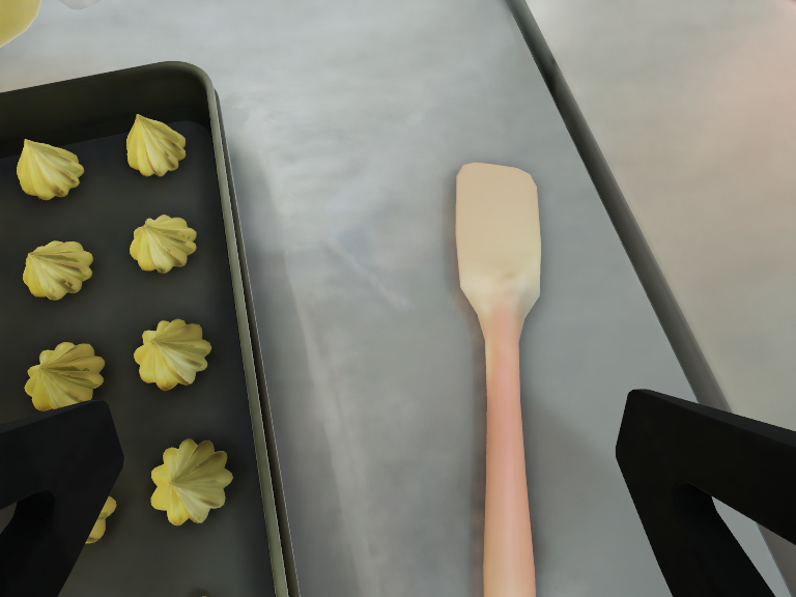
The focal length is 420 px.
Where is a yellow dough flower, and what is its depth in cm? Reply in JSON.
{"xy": [155, 141], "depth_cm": 23.8}
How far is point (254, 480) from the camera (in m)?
0.188
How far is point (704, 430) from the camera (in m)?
0.053
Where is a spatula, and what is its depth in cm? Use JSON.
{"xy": [512, 207], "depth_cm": 24.4}
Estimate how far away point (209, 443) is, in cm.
18.8
